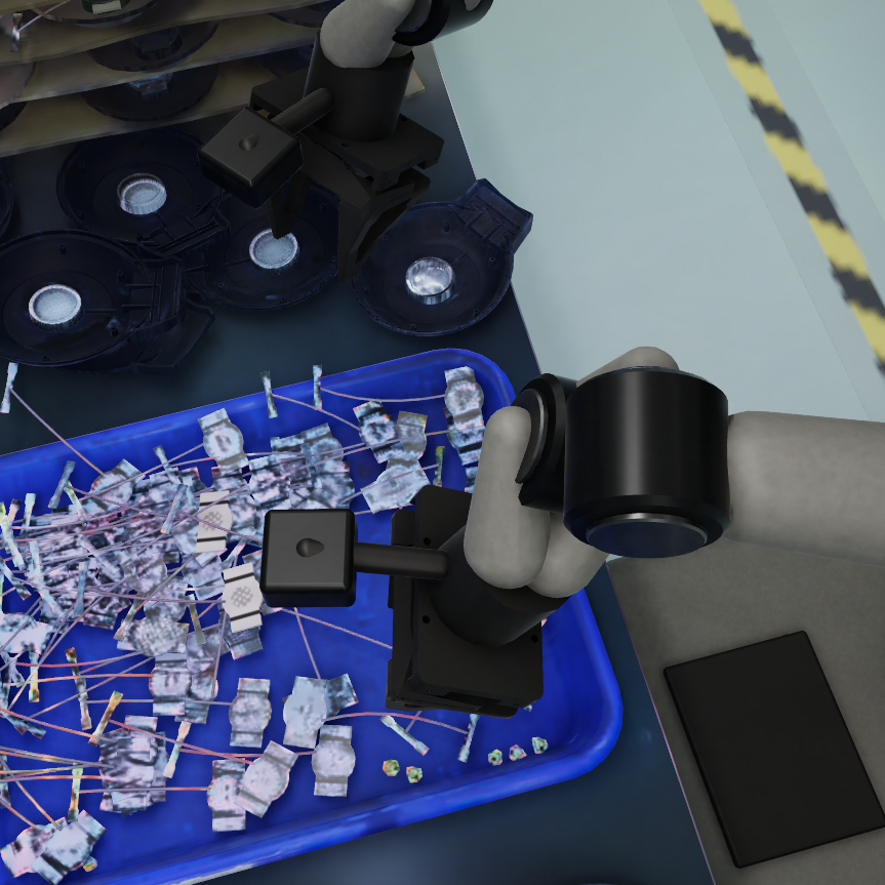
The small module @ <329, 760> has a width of 1.0 in.
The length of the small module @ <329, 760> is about 1.6 in.
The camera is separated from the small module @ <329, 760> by 31.1 in.
